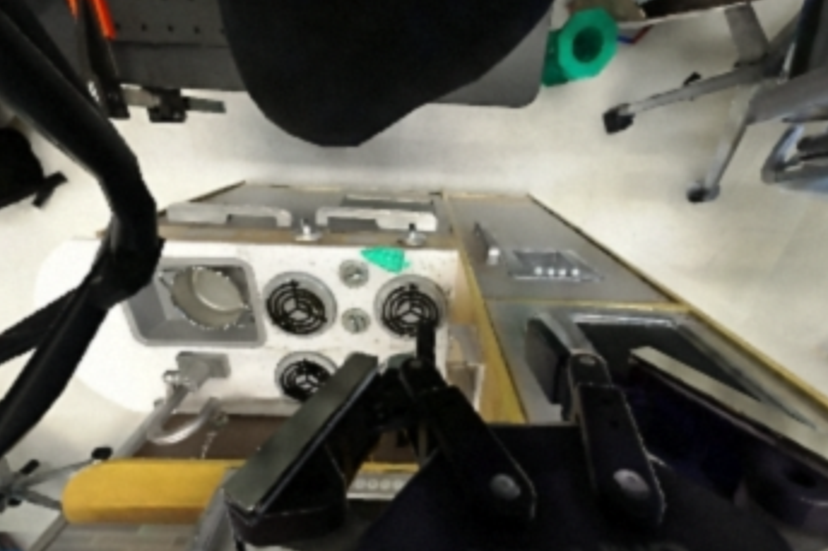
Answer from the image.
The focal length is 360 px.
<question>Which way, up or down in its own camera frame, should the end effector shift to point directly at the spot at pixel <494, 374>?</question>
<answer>down</answer>
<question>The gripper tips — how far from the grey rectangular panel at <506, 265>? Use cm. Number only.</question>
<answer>41.0</answer>
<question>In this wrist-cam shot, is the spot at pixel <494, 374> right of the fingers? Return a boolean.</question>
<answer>true</answer>
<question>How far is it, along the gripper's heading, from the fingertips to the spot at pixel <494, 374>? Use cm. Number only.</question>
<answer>12.0</answer>
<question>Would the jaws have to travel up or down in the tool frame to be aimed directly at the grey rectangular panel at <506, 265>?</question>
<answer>down</answer>
